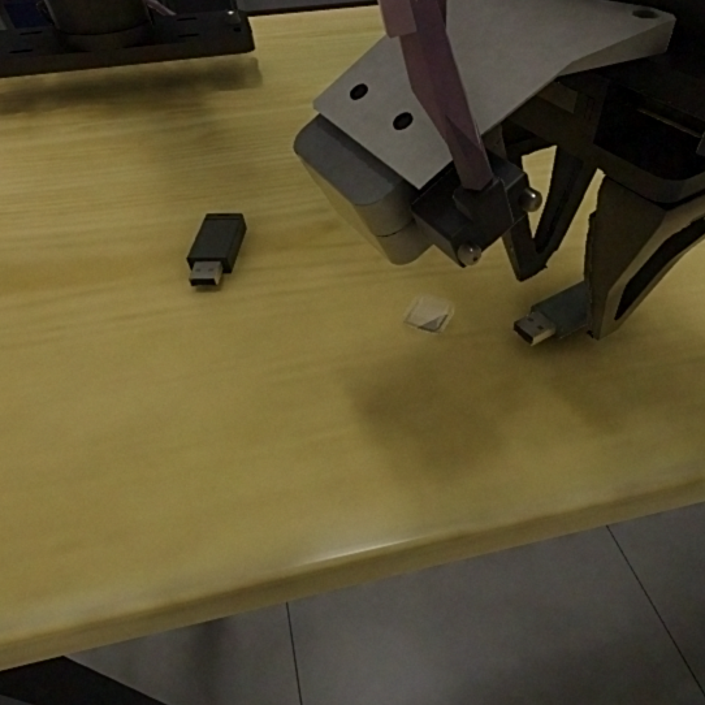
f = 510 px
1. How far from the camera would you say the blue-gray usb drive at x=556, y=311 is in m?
Approximately 0.21 m.
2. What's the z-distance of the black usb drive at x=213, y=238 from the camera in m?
Maybe 0.27 m.
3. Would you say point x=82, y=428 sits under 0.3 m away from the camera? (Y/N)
Y
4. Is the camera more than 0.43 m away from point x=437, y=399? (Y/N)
N
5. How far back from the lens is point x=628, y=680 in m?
Roughly 0.69 m from the viewpoint.
